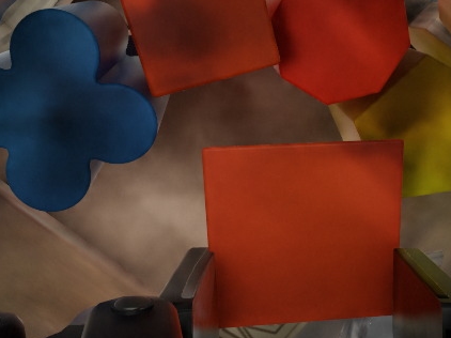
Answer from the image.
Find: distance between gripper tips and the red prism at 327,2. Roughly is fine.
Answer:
3 inches
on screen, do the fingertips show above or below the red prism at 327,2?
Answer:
below
